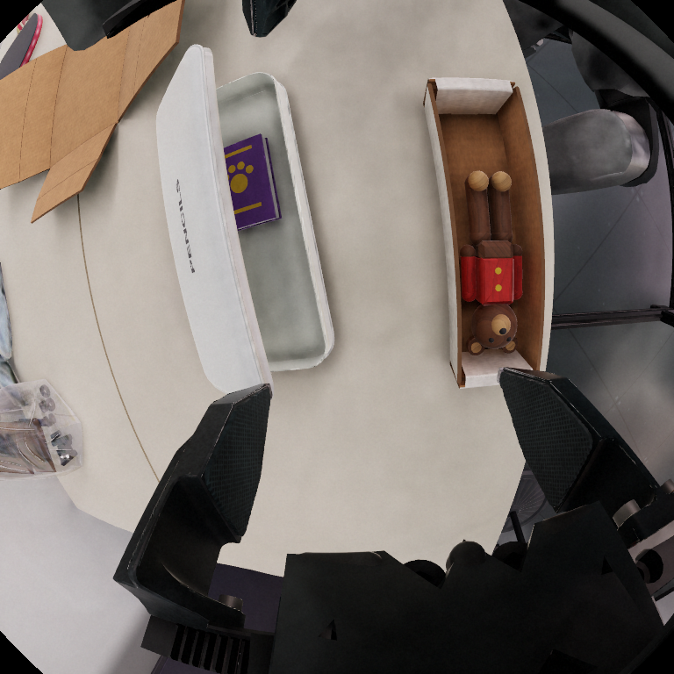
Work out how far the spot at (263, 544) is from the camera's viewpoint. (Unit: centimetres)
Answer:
31.5 cm
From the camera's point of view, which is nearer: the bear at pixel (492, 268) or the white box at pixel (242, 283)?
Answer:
the white box
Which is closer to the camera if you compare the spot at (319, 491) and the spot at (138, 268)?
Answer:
the spot at (138, 268)
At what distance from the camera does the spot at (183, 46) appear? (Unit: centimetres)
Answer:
15.3 cm
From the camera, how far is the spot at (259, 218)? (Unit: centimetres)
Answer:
17.6 cm
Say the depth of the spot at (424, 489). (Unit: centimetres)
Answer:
24.4 cm
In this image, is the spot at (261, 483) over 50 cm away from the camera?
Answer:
no
